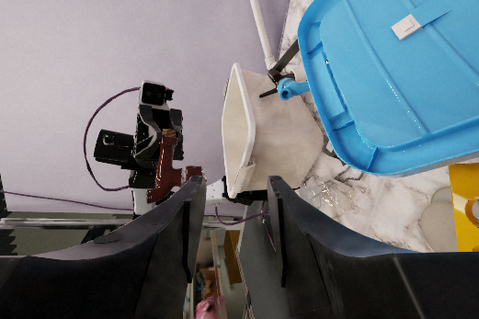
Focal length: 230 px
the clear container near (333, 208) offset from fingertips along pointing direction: 8 cm
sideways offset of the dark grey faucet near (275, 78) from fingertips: right by 8 cm
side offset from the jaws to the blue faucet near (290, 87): right by 9 cm
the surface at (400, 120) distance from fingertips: 13 cm
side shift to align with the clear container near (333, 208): right by 15 cm
